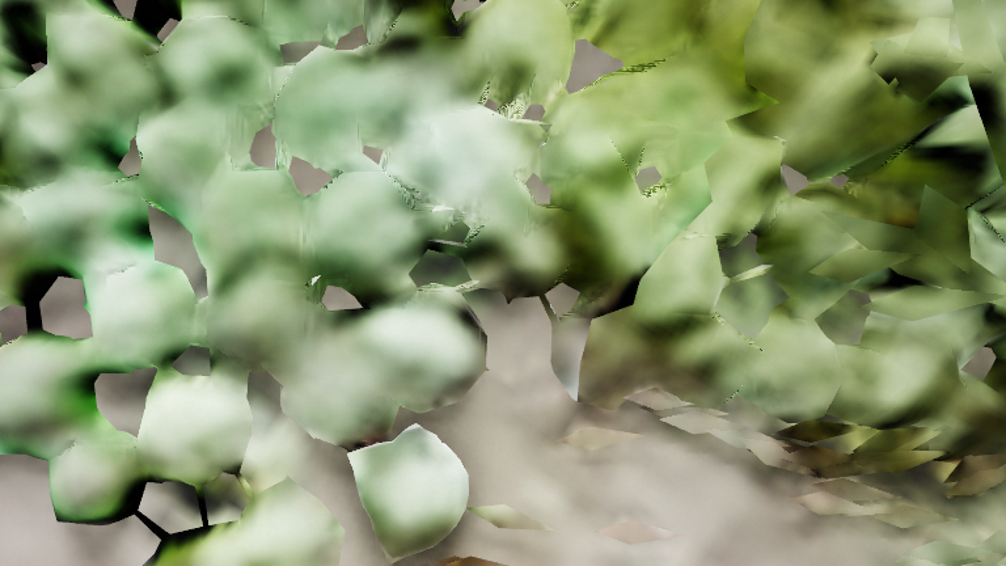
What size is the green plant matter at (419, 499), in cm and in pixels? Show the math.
True size ~ 1.1 cm
Edge pixels: (393, 440), (438, 542)
Size in the image = sqrt((438 - 393)**2 + (542 - 440)**2) = 111 px
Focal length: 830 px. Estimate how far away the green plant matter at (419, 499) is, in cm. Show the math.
Distance from the camera = focal length * true size / size in the image = 830 * 1.1 / 111 = 8.2 cm
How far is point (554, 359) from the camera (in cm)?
9.3
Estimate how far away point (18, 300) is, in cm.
9.1
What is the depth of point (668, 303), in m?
0.090
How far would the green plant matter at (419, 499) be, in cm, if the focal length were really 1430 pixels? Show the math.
Distance from the camera = focal length * true size / size in the image = 1430 * 1.1 / 111 = 14.2 cm
